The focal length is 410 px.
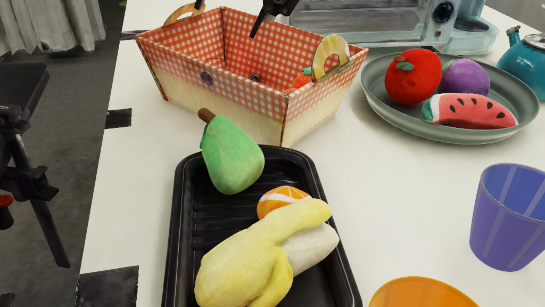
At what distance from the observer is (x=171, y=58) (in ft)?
1.752

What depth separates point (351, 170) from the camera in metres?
0.497

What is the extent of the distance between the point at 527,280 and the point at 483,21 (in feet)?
2.073

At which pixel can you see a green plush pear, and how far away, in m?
(223, 136), 0.411 m

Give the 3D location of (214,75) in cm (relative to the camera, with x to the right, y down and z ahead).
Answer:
(-7.0, -9.4, 49.5)

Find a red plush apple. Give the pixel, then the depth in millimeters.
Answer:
[422, 67], 562 millimeters

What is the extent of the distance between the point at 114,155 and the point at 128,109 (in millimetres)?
112

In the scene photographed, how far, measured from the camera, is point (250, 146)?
417 millimetres

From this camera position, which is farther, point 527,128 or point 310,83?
point 527,128

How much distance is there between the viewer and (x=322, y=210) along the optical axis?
335 mm

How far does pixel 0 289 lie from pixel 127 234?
1.120 metres

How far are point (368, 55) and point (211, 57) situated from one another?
1.007 feet

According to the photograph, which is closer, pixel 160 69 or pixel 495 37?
pixel 160 69

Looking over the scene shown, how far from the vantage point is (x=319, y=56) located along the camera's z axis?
46.4 centimetres

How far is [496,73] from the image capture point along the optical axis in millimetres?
662

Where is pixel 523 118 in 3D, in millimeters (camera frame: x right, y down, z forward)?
(352, -50, 574)

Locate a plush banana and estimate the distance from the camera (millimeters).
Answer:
(266,275), 319 millimeters

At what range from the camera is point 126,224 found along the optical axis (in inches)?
16.29

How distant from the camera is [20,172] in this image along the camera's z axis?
0.482m

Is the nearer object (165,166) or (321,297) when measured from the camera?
(321,297)
